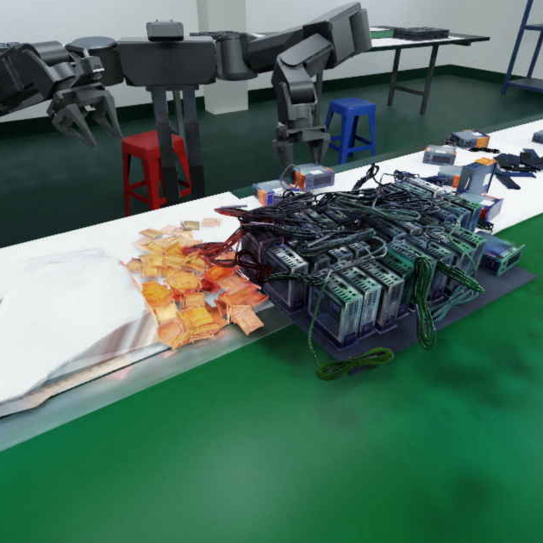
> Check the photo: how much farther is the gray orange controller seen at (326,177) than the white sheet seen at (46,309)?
339 millimeters.
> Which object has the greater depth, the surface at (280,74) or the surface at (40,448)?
The surface at (280,74).
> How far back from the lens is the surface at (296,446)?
445 millimeters.
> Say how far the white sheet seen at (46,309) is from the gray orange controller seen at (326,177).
608 millimeters.
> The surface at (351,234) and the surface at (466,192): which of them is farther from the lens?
The surface at (466,192).
